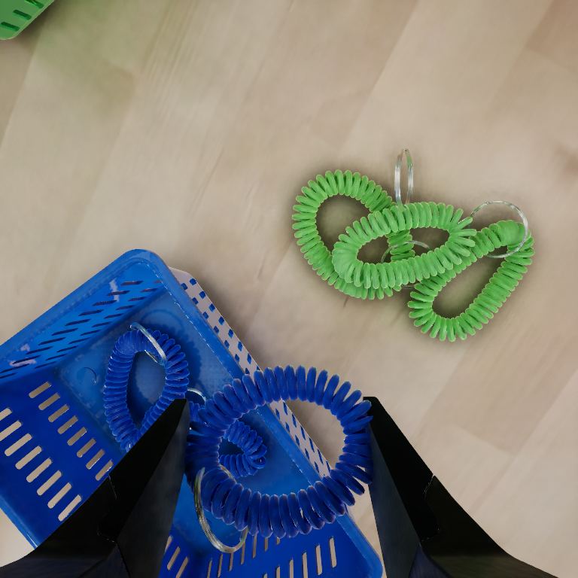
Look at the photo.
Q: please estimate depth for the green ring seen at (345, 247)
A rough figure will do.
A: 0.20 m.
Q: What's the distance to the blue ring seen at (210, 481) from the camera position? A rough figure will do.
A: 0.13 m.
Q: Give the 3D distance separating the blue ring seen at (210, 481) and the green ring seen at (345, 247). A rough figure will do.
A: 0.11 m.
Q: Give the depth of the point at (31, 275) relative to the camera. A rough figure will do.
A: 0.23 m.
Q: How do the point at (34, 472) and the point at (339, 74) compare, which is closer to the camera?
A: The point at (339, 74).
